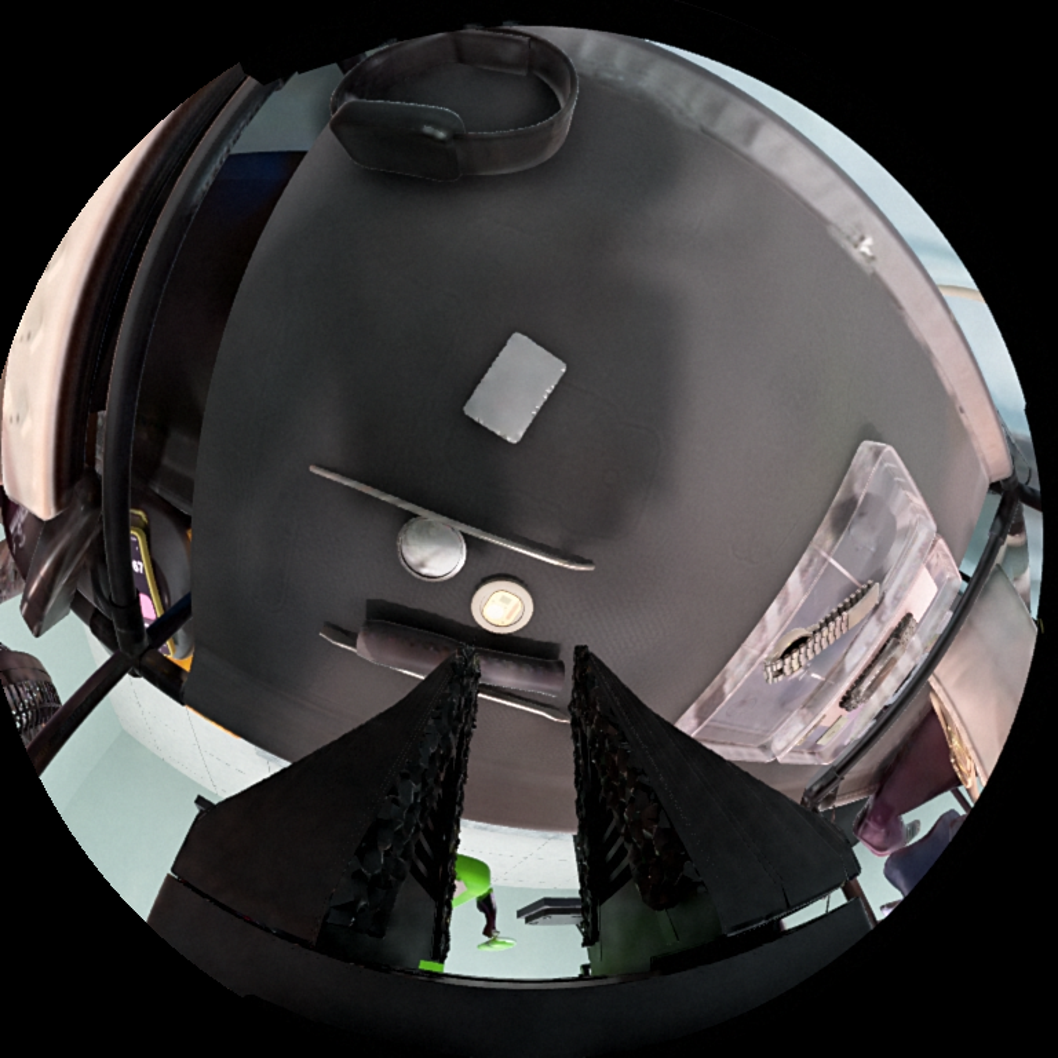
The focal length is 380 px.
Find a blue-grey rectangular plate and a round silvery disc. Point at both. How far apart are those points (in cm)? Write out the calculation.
Blue-grey rectangular plate: pixel (509, 387), depth ≈ 10.8 cm
Round silvery disc: pixel (424, 547), depth ≈ 12.6 cm
Difference in the image plane ≈ 5.7 cm
Depth difference = 12.6 - 10.8 = 1.8 cm
Straight-line distance = √(difference in the image plane² + depth difference²) = √(5.7² + 1.8²) = 6.0 cm
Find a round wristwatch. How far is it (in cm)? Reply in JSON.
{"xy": [796, 653], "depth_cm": 14.2}
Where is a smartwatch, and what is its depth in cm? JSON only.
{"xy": [437, 141], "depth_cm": 6.0}
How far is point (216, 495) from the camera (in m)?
0.12
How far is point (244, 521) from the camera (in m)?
0.12
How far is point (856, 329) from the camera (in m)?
0.10
